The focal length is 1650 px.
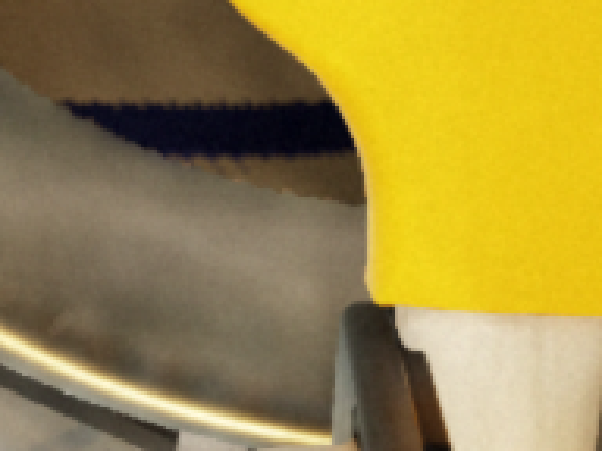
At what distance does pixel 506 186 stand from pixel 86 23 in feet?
0.273

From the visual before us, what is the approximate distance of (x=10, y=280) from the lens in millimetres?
176

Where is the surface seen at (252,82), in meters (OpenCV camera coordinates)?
(-0.007, -0.019, 0.223)

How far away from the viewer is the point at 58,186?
190mm

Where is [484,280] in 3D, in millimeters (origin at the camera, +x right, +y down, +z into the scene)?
(16, 5, 148)

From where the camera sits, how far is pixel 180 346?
0.613 feet

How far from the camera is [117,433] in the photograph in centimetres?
36.8

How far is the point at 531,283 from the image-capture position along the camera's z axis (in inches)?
5.85

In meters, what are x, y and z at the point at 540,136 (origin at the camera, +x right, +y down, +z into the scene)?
(0.021, -0.008, 0.145)

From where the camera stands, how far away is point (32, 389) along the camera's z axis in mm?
354

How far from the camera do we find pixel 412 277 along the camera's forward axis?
0.148 m

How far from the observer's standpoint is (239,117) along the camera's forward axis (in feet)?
0.715

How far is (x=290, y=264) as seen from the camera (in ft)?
0.667
